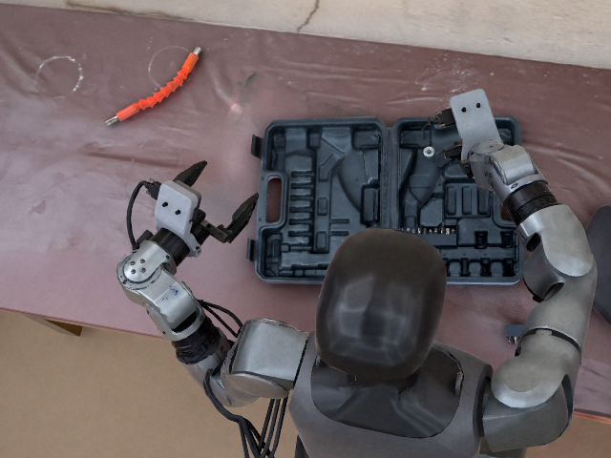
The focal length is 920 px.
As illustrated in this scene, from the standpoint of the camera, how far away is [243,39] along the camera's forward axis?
1488 millimetres

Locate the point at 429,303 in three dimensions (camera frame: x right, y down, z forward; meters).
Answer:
(0.107, 0.065, 0.802)

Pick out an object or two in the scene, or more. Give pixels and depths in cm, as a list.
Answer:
- grey bit holder strip (438,240): 131.9 cm
- orange flexible shaft (188,65): 147.2 cm

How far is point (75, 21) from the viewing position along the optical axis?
1546 millimetres

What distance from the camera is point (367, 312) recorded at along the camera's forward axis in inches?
30.84

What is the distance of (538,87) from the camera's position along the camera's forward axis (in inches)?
54.68

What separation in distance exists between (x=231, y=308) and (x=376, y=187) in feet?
0.919

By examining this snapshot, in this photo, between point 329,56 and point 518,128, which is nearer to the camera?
point 518,128

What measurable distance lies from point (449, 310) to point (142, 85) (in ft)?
1.999

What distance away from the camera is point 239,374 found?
1001 millimetres

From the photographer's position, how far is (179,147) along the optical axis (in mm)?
1448

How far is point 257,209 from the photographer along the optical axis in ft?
4.490

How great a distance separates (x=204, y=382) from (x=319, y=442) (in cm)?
20.8

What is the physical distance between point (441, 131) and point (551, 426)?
0.566m

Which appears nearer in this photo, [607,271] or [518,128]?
[607,271]

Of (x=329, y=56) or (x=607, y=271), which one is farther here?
(x=329, y=56)

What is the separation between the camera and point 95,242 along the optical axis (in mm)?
1421

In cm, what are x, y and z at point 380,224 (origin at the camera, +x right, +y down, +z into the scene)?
(10.8, -0.6, 133.5)
